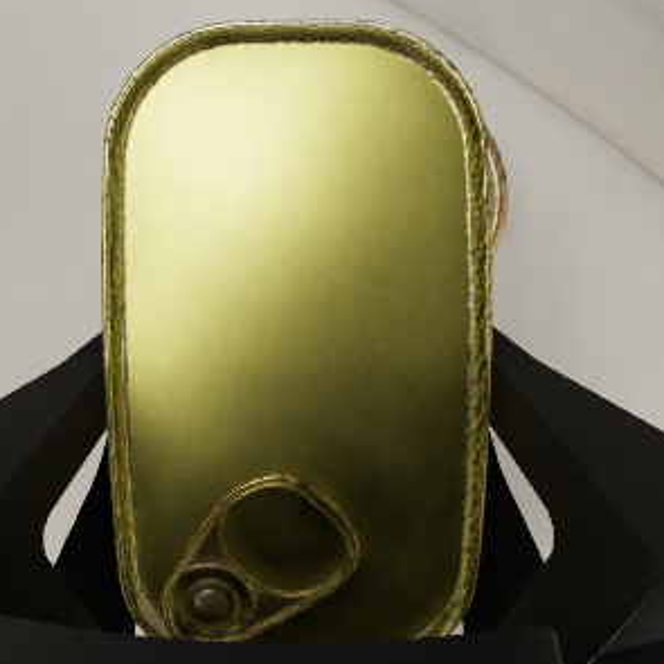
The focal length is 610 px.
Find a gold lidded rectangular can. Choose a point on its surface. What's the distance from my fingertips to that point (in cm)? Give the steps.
Where the fingertips would meet: at (298, 321), depth ≈ 11.9 cm
Gold lidded rectangular can: at (316, 467), depth ≈ 8.5 cm
Ahead = object depth - fingertip depth = 8.5 - 11.9 = -3.4 cm
Right of the fingertips ≈ 0.2 cm
Down from the fingertips ≈ 1.8 cm
Straight-line distance = sqrt(ahead^2 + right^2 + down^2) = sqrt((-3.4)^2 + 0.2^2 + 1.8^2) = 3.9 cm
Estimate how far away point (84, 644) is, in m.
0.04
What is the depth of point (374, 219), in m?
0.09
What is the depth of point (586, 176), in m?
0.21
